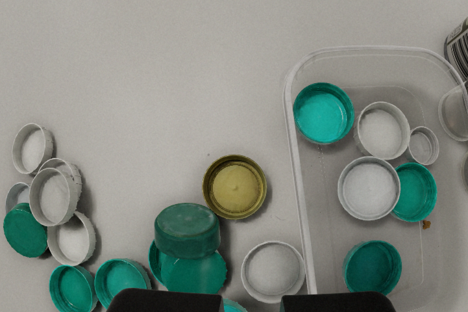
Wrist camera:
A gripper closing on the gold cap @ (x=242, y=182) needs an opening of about 4 cm.
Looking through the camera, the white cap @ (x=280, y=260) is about 19 cm away.
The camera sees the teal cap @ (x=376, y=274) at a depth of 19 cm.
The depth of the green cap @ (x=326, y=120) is 19 cm.
